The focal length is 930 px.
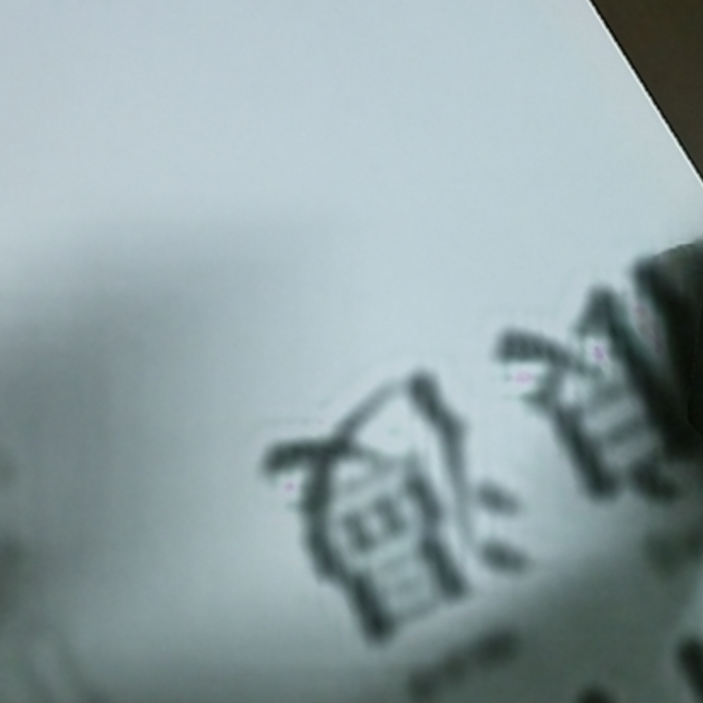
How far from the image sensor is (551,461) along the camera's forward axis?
91 mm

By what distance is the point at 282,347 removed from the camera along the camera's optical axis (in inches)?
3.59

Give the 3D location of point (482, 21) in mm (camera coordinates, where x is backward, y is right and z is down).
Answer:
(-97, 13, -34)

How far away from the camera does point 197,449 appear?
9.0cm

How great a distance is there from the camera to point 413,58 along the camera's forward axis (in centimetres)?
9.6

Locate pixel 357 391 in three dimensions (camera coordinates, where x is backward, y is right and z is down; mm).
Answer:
(-91, 0, 4)

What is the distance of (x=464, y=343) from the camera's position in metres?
0.092

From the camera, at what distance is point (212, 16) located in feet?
0.313

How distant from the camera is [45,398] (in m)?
0.089

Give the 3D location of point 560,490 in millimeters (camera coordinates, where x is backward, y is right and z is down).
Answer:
(-91, 19, 13)

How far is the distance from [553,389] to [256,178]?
3.6cm

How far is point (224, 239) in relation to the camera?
0.092 m

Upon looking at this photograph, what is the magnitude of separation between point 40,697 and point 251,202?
5.1cm

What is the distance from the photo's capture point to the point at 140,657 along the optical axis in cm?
8.7

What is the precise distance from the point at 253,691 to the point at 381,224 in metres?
0.046

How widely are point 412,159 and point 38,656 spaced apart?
6.0cm
